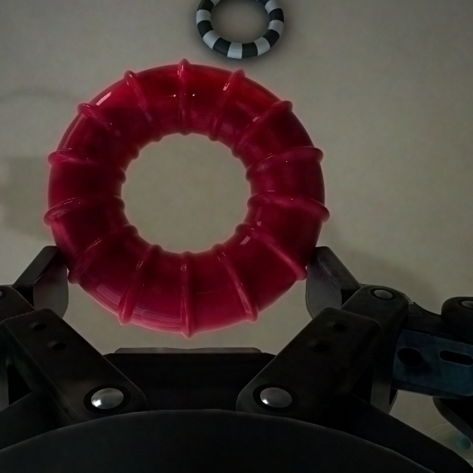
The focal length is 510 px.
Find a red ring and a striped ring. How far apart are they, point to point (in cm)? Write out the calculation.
Red ring: at (181, 104), depth ≈ 17.1 cm
Striped ring: at (272, 31), depth ≈ 34.4 cm
Difference across the image ≈ 9.8 cm
Depth difference = 34.4 − 17.1 = 17.3 cm
Distance = √(difference across the image² + depth difference²) = √(9.8² + 17.3²) = 19.9 cm
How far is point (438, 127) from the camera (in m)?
0.334
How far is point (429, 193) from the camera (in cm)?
32.0
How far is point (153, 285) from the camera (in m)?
0.150
